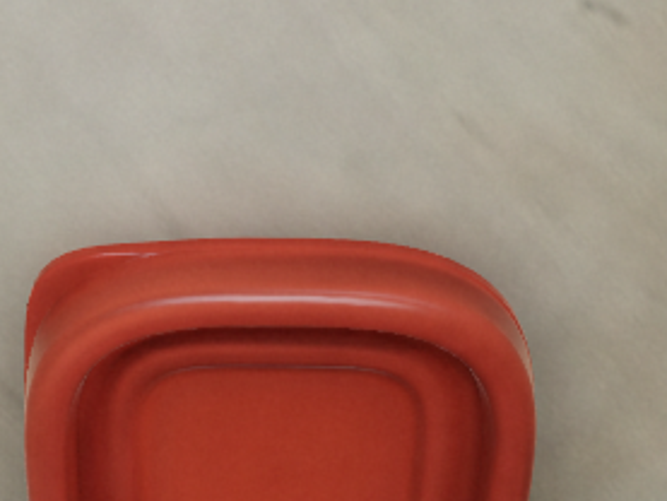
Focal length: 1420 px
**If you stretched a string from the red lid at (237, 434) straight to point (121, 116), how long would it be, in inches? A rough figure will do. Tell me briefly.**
Roughly 2 inches in a straight line.

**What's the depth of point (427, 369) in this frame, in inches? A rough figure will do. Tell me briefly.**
The depth is 7 inches.

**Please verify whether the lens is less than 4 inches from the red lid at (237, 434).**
Nope.

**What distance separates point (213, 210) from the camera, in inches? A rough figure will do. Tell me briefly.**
Maybe 7 inches.

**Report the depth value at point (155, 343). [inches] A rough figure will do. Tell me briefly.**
The depth is 7 inches.

